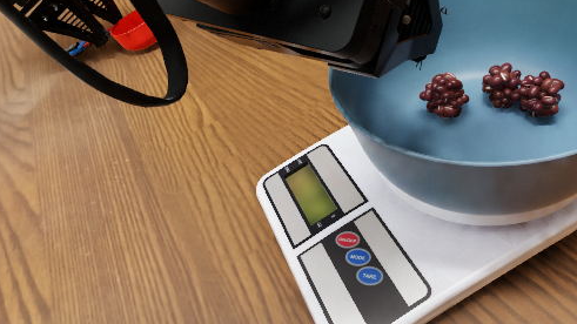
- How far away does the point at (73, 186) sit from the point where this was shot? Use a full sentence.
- From the viewpoint of this photo, the point at (73, 186) is 16.5 inches away.
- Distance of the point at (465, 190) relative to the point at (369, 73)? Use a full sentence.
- Between the point at (369, 73) and the point at (465, 190), the distance is 3.2 inches.
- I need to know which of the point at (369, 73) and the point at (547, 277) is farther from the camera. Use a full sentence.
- Of the pair the point at (369, 73) and the point at (547, 277), the one farther out is the point at (547, 277).
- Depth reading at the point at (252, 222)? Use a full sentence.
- In this image, the depth of the point at (252, 222) is roughly 12.8 inches.
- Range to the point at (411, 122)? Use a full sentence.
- Relative to the camera, the point at (411, 122) sits at a depth of 11.2 inches.
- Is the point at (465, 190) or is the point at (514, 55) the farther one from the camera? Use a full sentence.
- When the point at (465, 190) and the point at (514, 55) are compared by camera distance, the farther is the point at (514, 55).
